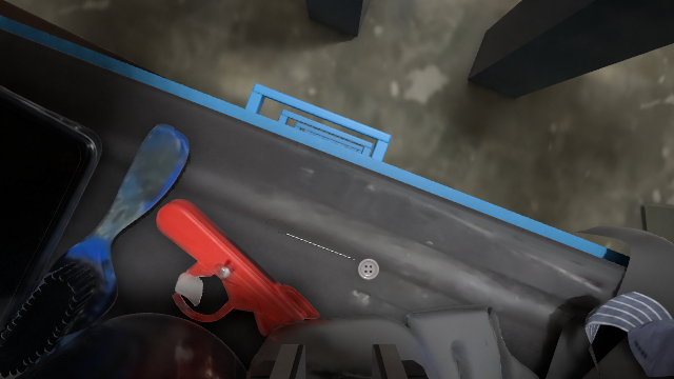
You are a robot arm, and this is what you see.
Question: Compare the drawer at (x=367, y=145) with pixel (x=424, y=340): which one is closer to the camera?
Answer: Pixel (x=424, y=340) is closest.

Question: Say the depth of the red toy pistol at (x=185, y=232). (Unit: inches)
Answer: Roughly 9.7in.

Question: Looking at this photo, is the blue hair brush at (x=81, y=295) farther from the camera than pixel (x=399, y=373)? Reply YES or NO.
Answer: YES

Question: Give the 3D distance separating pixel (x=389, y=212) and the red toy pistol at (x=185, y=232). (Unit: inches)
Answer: They're about 4.2in apart.

